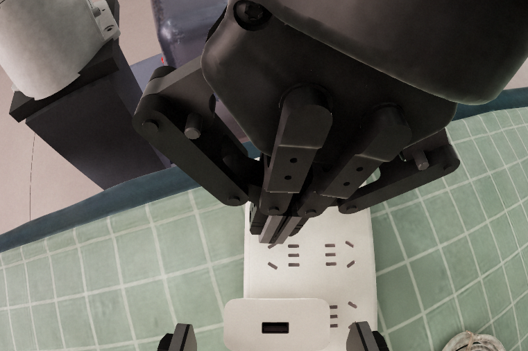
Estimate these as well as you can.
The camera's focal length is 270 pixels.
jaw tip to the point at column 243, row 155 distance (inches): 3.4
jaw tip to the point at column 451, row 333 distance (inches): 7.1
